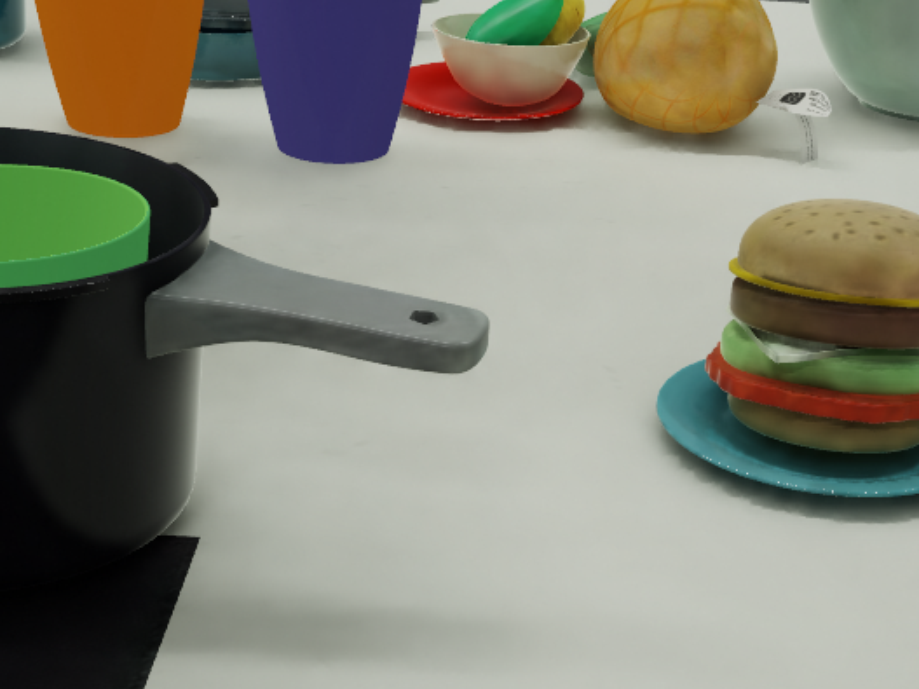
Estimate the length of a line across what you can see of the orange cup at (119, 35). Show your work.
Actual size ≈ 6.7 cm
Endpoints: (42, 35), (198, 35)
Apparent size = 198 - 42 = 156 px
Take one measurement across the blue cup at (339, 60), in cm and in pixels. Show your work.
Actual size ≈ 6.6 cm
Endpoints: (258, 59), (411, 62)
Apparent size = √((411 - 258)² + (62 - 59)²) = 153 px
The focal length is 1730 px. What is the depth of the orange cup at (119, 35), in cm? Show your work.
Depth = focal length · actual size / apparent size = 1730 · 6.7 / 156 = 74.3 cm
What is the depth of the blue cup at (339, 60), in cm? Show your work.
Depth = focal length · actual size / apparent size = 1730 · 6.6 / 153 = 74.6 cm
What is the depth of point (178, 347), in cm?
40.2
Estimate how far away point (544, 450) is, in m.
0.51
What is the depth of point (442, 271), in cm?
64.6
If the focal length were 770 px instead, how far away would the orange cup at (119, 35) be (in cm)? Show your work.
Depth = focal length · actual size / apparent size = 770 · 6.7 / 156 = 33.1 cm
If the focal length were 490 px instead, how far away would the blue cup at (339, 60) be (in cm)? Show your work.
Depth = focal length · actual size / apparent size = 490 · 6.6 / 153 = 21.1 cm
